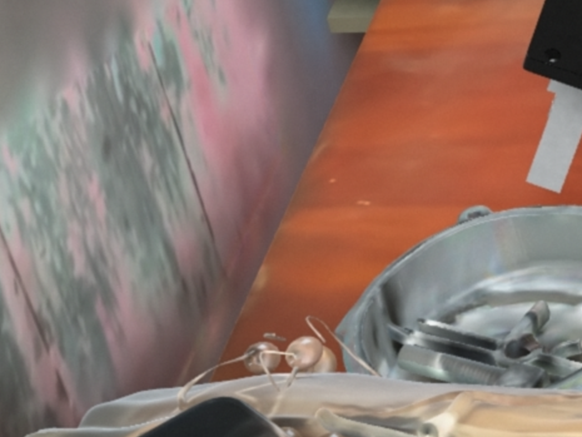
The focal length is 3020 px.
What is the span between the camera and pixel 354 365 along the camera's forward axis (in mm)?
1110

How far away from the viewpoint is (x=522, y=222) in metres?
1.148

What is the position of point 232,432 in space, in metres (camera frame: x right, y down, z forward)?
(-0.016, 0.058, 0.823)

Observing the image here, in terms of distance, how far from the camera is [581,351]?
1117 mm

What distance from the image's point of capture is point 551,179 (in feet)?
3.650

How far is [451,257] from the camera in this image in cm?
115.6

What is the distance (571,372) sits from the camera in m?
1.105

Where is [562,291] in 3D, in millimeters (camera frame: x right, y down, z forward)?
(104, 28, 1150)

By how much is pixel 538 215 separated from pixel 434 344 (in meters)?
0.063

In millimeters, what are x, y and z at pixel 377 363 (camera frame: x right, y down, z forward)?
(32, 54, 1132)

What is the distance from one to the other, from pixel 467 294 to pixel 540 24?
0.189 metres

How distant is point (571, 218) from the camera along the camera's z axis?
1138 mm

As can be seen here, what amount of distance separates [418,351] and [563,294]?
0.209 feet

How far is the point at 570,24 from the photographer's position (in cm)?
99.8

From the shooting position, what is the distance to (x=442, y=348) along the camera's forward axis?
113.6cm
